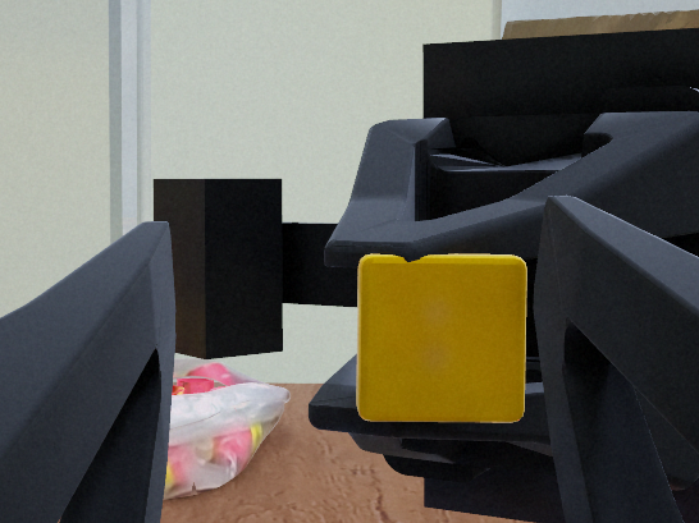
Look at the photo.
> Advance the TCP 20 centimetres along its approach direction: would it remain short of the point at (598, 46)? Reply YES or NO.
NO
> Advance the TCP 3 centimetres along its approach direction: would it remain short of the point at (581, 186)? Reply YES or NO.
YES
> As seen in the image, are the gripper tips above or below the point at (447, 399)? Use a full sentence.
In the image, the gripper tips are above the point at (447, 399).
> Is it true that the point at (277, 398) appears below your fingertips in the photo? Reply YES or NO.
YES.
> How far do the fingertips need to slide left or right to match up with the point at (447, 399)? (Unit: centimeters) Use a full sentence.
Measured left/right from the fingertips, the point at (447, 399) sits 1.4 centimetres right.
